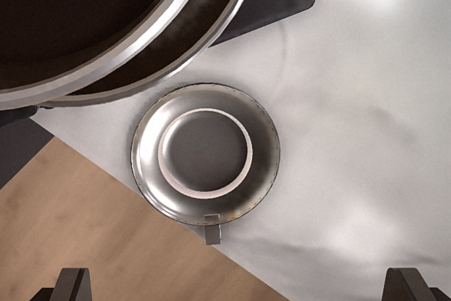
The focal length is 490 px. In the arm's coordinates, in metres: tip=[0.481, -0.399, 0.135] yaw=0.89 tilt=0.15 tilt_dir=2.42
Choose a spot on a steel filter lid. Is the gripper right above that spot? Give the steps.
Steel filter lid: at (226, 146)
Going straight down, the gripper lands at: (220, 166)
Gap right in the picture ~ 0.003 m
Gap up in the picture ~ 0.010 m
Picture right, in the arm's axes = (cos(yaw), sin(yaw)) = (cos(0.89), sin(0.89)) = (0.629, 0.777)
Picture up, in the arm's axes = (-sin(yaw), cos(yaw)) = (-0.777, 0.629)
Move = gap right * picture right + gap up * picture up = 0.003 * (0.629, 0.777) + 0.010 * (-0.777, 0.629) = (-0.006, 0.009) m
Target = tip + move = (0.481, -0.399) + (-0.006, 0.009) = (0.475, -0.390) m
Distance to move = sqrt((-0.006)**2 + 0.009**2) = 0.011 m
Lined up (within 0.02 m)? 0.011 < 0.02, so yes
